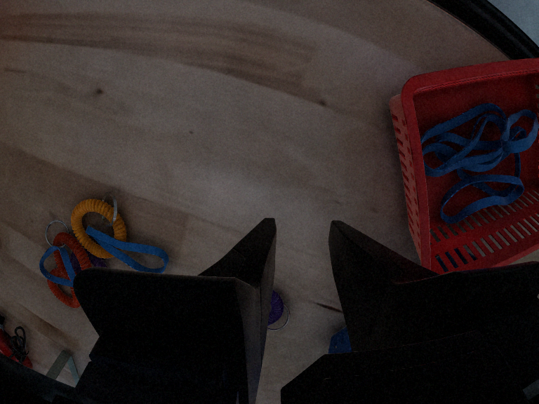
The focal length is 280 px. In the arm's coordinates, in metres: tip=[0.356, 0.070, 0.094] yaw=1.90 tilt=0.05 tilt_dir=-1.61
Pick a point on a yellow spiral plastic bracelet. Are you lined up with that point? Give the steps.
Yellow spiral plastic bracelet: pixel (78, 214)
Going straight down, the gripper lands at: (296, 184)
Gap right in the image ~ -0.163 m
Gap up in the image ~ -0.025 m
Image right, in the arm's axes = (cos(yaw), sin(yaw)) = (cos(1.90), sin(1.90)) = (-0.323, 0.946)
Image up, in the arm's axes = (-sin(yaw), cos(yaw)) = (-0.946, -0.323)
Move = gap right * image right + gap up * image up = -0.163 * (-0.323, 0.946) + (-0.025) * (-0.946, -0.323) = (0.076, -0.146) m
Target = tip + move = (0.356, 0.070) + (0.076, -0.146) = (0.432, -0.076) m
Length of the move = sqrt(0.076**2 + (-0.146)**2) = 0.165 m
Lined up (within 0.02 m)? 0.165 >= 0.02, so no
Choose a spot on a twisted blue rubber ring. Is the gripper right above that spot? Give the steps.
Twisted blue rubber ring: pixel (449, 151)
Going straight down, the gripper lands at: (296, 184)
Gap right in the image ~ 0.091 m
Gap up in the image ~ 0.030 m
Image right, in the arm's axes = (cos(yaw), sin(yaw)) = (cos(1.90), sin(1.90)) = (-0.323, 0.946)
Image up, in the arm's axes = (-sin(yaw), cos(yaw)) = (-0.946, -0.323)
Move = gap right * image right + gap up * image up = 0.091 * (-0.323, 0.946) + 0.030 * (-0.946, -0.323) = (-0.058, 0.076) m
Target = tip + move = (0.356, 0.070) + (-0.058, 0.076) = (0.298, 0.146) m
Length of the move = sqrt((-0.058)**2 + 0.076**2) = 0.096 m
Lined up (within 0.02 m)? 0.096 >= 0.02, so no
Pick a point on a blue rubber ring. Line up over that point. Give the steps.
Blue rubber ring: pixel (460, 121)
Going straight down, the gripper lands at: (296, 184)
Gap right in the image ~ 0.103 m
Gap up in the image ~ 0.049 m
Image right, in the arm's axes = (cos(yaw), sin(yaw)) = (cos(1.90), sin(1.90)) = (-0.323, 0.946)
Image up, in the arm's axes = (-sin(yaw), cos(yaw)) = (-0.946, -0.323)
Move = gap right * image right + gap up * image up = 0.103 * (-0.323, 0.946) + 0.049 * (-0.946, -0.323) = (-0.080, 0.082) m
Target = tip + move = (0.356, 0.070) + (-0.080, 0.082) = (0.276, 0.152) m
Length of the move = sqrt((-0.080)**2 + 0.082**2) = 0.115 m
Lined up to begin with (within 0.02 m)? 0.115 >= 0.02, so no
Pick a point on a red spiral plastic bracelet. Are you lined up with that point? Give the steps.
Red spiral plastic bracelet: pixel (77, 247)
Going straight down, the gripper lands at: (296, 184)
Gap right in the image ~ -0.170 m
Gap up in the image ~ -0.052 m
Image right, in the arm's axes = (cos(yaw), sin(yaw)) = (cos(1.90), sin(1.90)) = (-0.323, 0.946)
Image up, in the arm's axes = (-sin(yaw), cos(yaw)) = (-0.946, -0.323)
Move = gap right * image right + gap up * image up = -0.170 * (-0.323, 0.946) + (-0.052) * (-0.946, -0.323) = (0.104, -0.144) m
Target = tip + move = (0.356, 0.070) + (0.104, -0.144) = (0.460, -0.074) m
Length of the move = sqrt(0.104**2 + (-0.144)**2) = 0.178 m
Lined up (within 0.02 m)? 0.178 >= 0.02, so no
